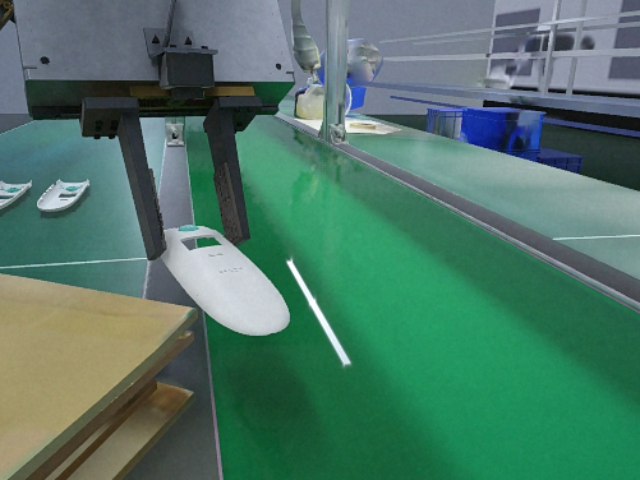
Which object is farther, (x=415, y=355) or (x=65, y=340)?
(x=415, y=355)

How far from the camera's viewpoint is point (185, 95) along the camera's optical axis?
0.851ft

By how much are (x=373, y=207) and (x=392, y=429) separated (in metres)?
0.400

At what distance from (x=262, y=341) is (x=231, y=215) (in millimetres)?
80

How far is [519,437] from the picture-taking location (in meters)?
0.237

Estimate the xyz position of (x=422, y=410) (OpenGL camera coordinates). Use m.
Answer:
(0.050, -0.084, -0.254)

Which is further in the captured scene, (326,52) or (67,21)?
(326,52)

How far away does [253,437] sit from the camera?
23.2 cm

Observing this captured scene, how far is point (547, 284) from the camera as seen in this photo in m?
0.408

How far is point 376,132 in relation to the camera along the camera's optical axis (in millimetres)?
1406

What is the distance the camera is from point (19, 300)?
23.4 cm

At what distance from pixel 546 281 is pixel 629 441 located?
0.190 metres

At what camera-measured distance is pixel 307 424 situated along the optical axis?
24.1 centimetres

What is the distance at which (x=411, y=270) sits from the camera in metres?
0.429

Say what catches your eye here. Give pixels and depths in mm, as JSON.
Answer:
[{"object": "white thermometer shell", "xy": [206, 270], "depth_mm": 245}]

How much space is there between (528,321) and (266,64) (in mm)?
240

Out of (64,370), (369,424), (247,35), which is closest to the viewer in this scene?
(64,370)

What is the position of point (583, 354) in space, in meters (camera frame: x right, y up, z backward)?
(0.157, -0.068, -0.308)
